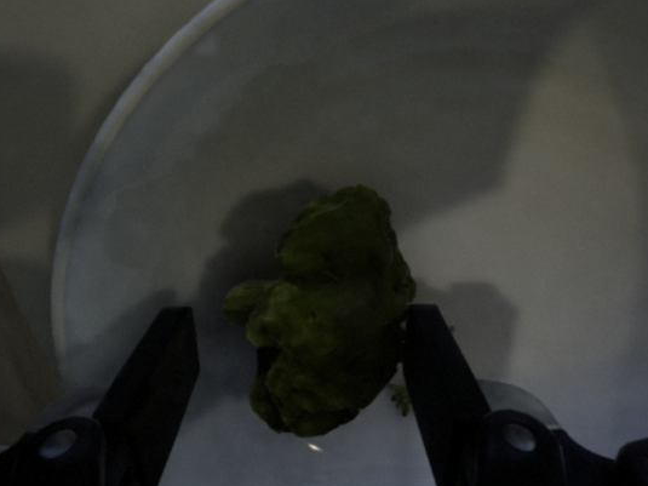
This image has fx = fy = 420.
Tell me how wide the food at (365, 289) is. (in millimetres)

The food at (365, 289) is roughly 42 millimetres across.

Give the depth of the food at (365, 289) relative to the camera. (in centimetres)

Seen from the camera, the food at (365, 289) lies at a depth of 9.4 centimetres.

